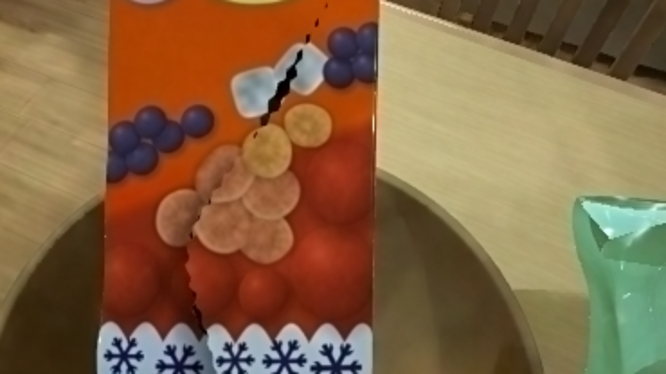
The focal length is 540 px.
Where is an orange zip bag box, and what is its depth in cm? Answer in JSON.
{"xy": [261, 283], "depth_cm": 14.2}
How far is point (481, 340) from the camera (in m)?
0.299
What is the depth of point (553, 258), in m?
0.423
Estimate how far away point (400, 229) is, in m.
0.324
